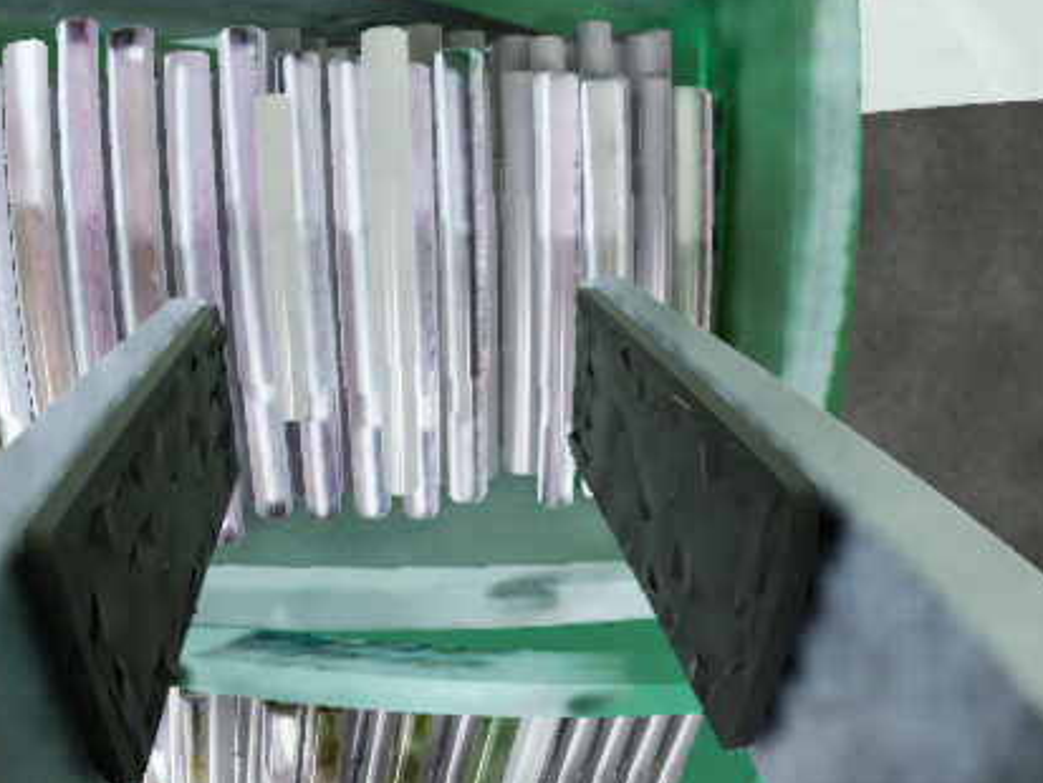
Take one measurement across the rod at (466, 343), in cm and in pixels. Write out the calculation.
Actual size ~ 12.7 cm
Endpoints: (457, 48), (471, 502)
Apparent size = sqrt((471 - 457)**2 + (502 - 48)**2) = 454 px
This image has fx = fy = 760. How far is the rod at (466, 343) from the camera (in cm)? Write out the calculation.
Distance from the camera = focal length * actual size / apparent size = 760 * 12.7 / 454 = 21.3 cm
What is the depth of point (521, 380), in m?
0.225
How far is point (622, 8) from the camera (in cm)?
23.0
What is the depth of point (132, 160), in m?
0.177
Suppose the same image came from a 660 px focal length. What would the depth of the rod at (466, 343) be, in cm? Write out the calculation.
Distance from the camera = focal length * actual size / apparent size = 660 * 12.7 / 454 = 18.5 cm
